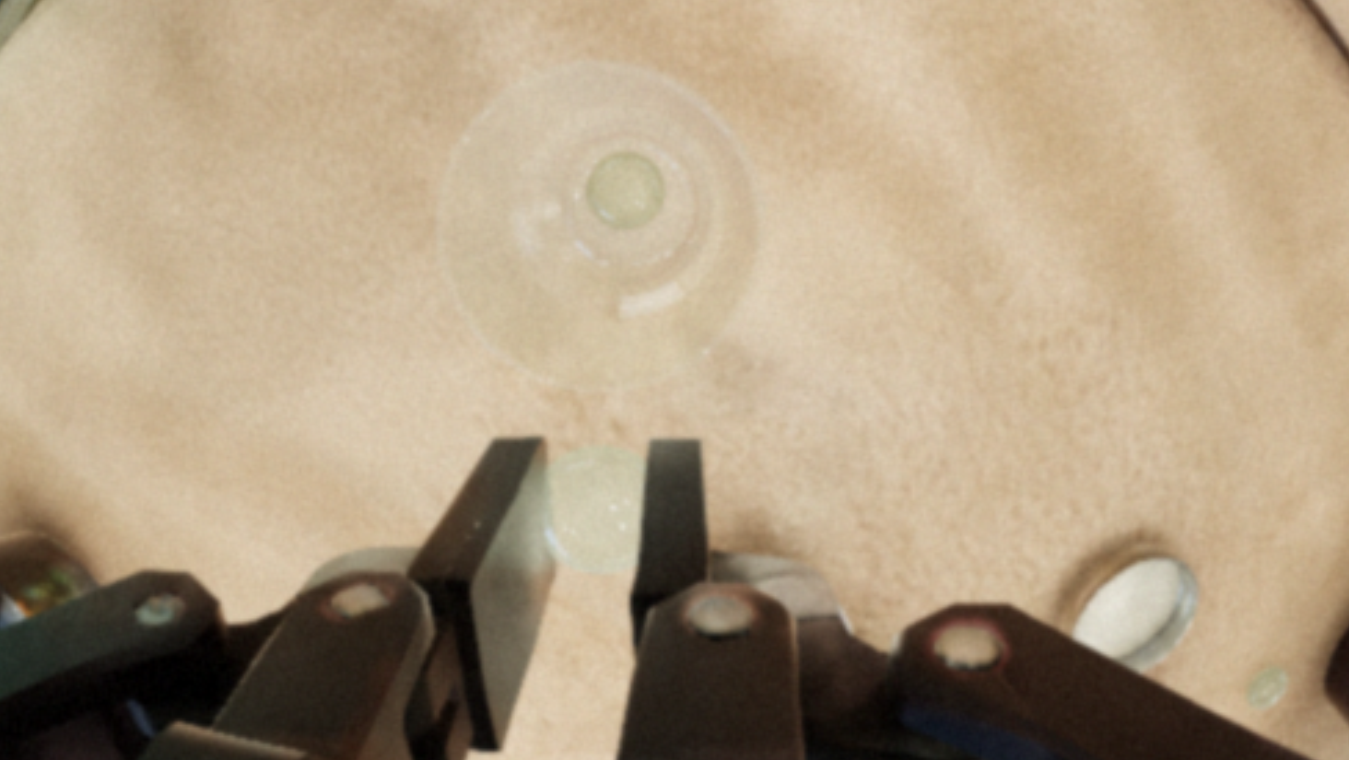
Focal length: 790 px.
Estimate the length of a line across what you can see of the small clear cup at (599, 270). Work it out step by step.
Physical size: about 5.1 cm
Endpoints: (599, 61), (599, 392)
Apparent size = 392 - 61 = 331 px
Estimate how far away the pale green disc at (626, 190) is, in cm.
16.0
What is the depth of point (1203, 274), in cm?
17.8
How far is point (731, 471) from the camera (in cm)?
18.8
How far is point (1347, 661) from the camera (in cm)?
19.1
